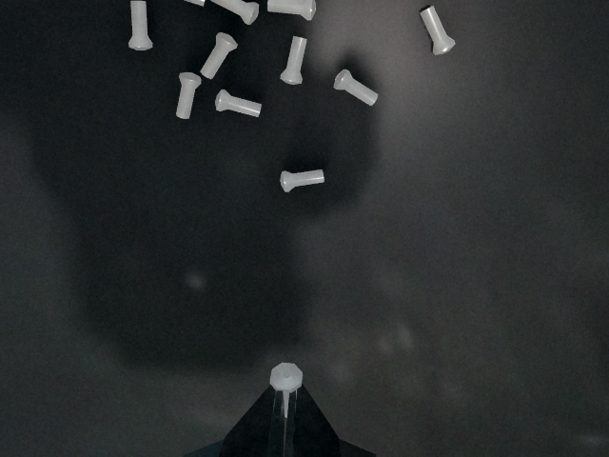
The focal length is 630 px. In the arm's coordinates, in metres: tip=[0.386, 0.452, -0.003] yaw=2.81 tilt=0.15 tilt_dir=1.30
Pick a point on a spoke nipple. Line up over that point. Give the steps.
Spoke nipple: at (140, 10)
Spot straight below the gripper: (291, 241)
Offset right in the image: about -0.038 m
Offset up in the image: about 0.066 m
Image right, in the arm's axes = (cos(yaw), sin(yaw)) = (cos(2.81), sin(2.81)) = (-0.946, 0.326)
Image up, in the arm's axes = (-sin(yaw), cos(yaw)) = (-0.326, -0.946)
Move = offset right * image right + offset up * image up = -0.038 * (-0.946, 0.326) + 0.066 * (-0.326, -0.946) = (0.014, -0.075) m
New position = tip + move = (0.386, 0.452) + (0.014, -0.075) = (0.400, 0.377) m
Length of the move = sqrt(0.014^2 + (-0.075)^2) = 0.076 m
Already lined up (within 0.02 m)? 0.076 >= 0.02, so no
